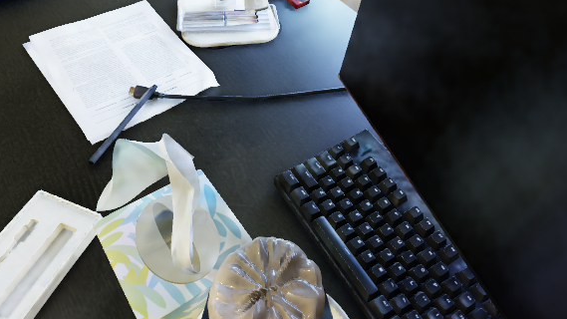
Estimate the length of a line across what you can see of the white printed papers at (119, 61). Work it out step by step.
True size ≈ 22.3 cm
Edges: (56, 92), (176, 35)
Size in the image = √((176 - 56)² + (92 - 35)²) = 133 px
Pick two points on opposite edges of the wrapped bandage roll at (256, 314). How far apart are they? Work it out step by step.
True size ≈ 4.5 cm
Edges: (208, 314), (322, 314)
Size in the image = 322 - 208 = 114 px
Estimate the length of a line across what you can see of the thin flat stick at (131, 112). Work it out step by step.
True size ≈ 15.6 cm
Edges: (89, 164), (155, 84)
Size in the image = √((155 - 89)² + (164 - 84)²) = 104 px
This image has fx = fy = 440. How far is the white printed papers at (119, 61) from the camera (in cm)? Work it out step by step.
Distance from the camera = focal length · true size / size in the image = 440 · 22.3 / 133 = 73.8 cm
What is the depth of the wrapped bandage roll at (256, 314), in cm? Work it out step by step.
Distance from the camera = focal length · true size / size in the image = 440 · 4.5 / 114 = 17.4 cm
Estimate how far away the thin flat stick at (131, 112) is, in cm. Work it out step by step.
Distance from the camera = focal length · true size / size in the image = 440 · 15.6 / 104 = 66.0 cm
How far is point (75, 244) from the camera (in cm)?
50.2
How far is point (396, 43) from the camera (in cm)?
46.1
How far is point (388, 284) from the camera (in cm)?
46.9
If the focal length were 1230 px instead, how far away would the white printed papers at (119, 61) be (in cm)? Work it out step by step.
Distance from the camera = focal length · true size / size in the image = 1230 · 22.3 / 133 = 206.2 cm
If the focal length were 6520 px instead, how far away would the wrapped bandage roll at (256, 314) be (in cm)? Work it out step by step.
Distance from the camera = focal length · true size / size in the image = 6520 · 4.5 / 114 = 257.4 cm
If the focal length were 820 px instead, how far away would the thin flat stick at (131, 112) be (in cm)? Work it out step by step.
Distance from the camera = focal length · true size / size in the image = 820 · 15.6 / 104 = 123.0 cm
